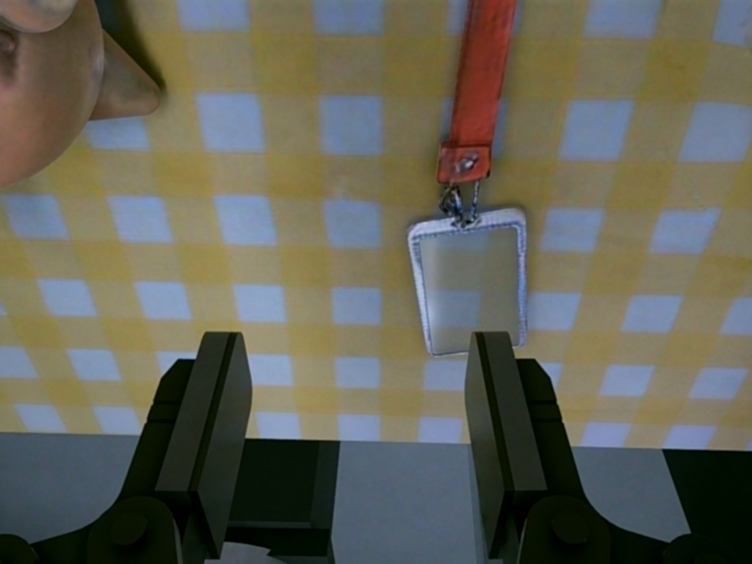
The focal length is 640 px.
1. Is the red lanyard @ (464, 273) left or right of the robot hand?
right
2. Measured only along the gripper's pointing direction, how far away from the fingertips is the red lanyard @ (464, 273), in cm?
17.2
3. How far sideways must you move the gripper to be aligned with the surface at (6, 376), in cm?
left: 23.1
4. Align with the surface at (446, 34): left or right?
right
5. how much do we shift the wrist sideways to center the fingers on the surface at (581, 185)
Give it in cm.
right: 10.0
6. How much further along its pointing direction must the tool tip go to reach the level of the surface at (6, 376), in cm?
18.5
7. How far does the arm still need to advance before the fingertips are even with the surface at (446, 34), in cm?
17.4
